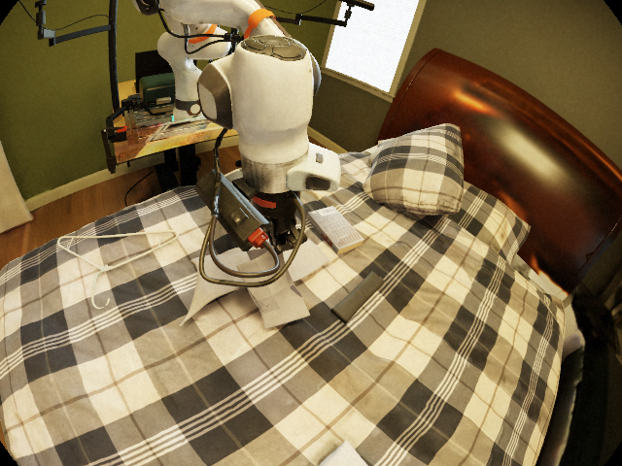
Give me the difference in range between the plaid pillow at <425, 185> and the white clothes hanger at <104, 269>, the first being farther. Round it.
Roughly 33 cm.
Let me know the depth of the dark elongated box at <352, 304>. Round it.
Roughly 62 cm.
What distance separates pixel <103, 91> from the camera? Round it.
Roughly 122 cm.
